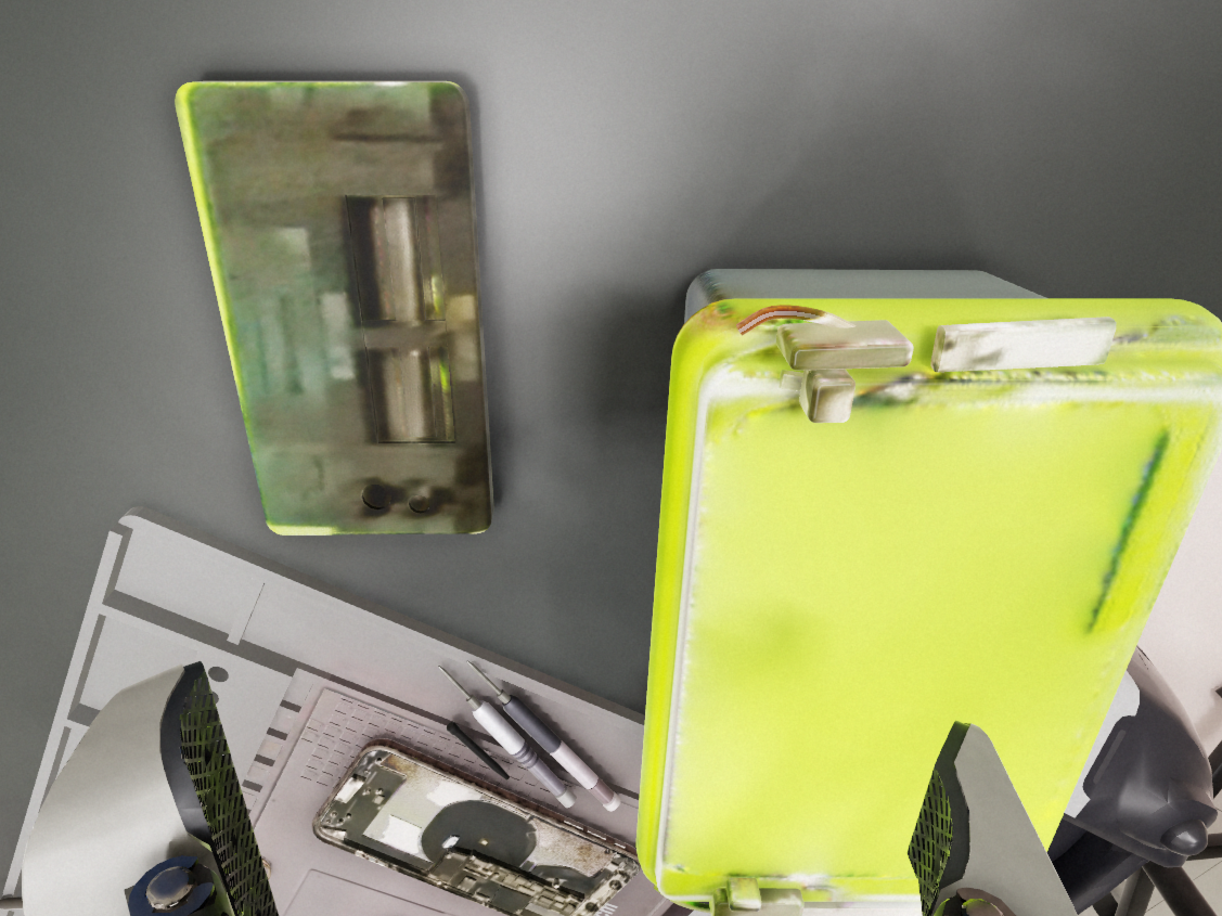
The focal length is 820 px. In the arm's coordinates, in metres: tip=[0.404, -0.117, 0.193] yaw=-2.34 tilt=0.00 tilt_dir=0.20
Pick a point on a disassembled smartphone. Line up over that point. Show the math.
Disassembled smartphone: at (523, 859)
Going straight down, the gripper lands at: (586, 410)
Offset right in the image ≈ -0.030 m
Offset up in the image ≈ -0.223 m
Image right, in the arm's axes = (cos(yaw), sin(yaw)) = (cos(-2.34), sin(-2.34)) = (-0.696, -0.718)
Image up, in the arm's axes = (-sin(yaw), cos(yaw)) = (0.718, -0.696)
Move = offset right · image right + offset up · image up = -0.030 · (-0.696, -0.718) + (-0.223) · (0.718, -0.696) = (-0.139, 0.177) m
Goal = tip + move = (0.404, -0.117) + (-0.139, 0.177) = (0.265, 0.060) m
Distance to move = √((-0.139)² + 0.177²) = 0.225 m
Lined up before moving (within 0.02 m)? 0.225 ≥ 0.02, so no
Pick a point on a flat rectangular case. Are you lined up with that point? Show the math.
Flat rectangular case: at (395, 418)
Going straight down, the gripper lands at: (586, 410)
Offset right in the image ≈ -0.062 m
Offset up in the image ≈ 0.002 m
Image right, in the arm's axes = (cos(yaw), sin(yaw)) = (cos(-2.34), sin(-2.34)) = (-0.696, -0.718)
Image up, in the arm's axes = (-sin(yaw), cos(yaw)) = (0.718, -0.696)
Move = offset right · image right + offset up · image up = -0.062 · (-0.696, -0.718) + 0.002 · (0.718, -0.696) = (0.045, 0.043) m
Goal = tip + move = (0.404, -0.117) + (0.045, 0.043) = (0.449, -0.074) m
Distance to move = √(0.045² + 0.043²) = 0.062 m
Lined up (within 0.02 m)? 0.062 ≥ 0.02, so no
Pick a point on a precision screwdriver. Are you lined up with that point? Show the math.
Precision screwdriver: at (516, 705)
Going straight down, the gripper lands at: (586, 410)
Offset right in the image ≈ -0.028 m
Offset up in the image ≈ -0.122 m
Image right, in the arm's axes = (cos(yaw), sin(yaw)) = (cos(-2.34), sin(-2.34)) = (-0.696, -0.718)
Image up, in the arm's axes = (-sin(yaw), cos(yaw)) = (0.718, -0.696)
Move = offset right · image right + offset up · image up = -0.028 · (-0.696, -0.718) + (-0.122) · (0.718, -0.696) = (-0.068, 0.105) m
Goal = tip + move = (0.404, -0.117) + (-0.068, 0.105) = (0.336, -0.012) m
Distance to move = √((-0.068)² + 0.105²) = 0.125 m
Lined up (within 0.02 m)? 0.125 ≥ 0.02, so no
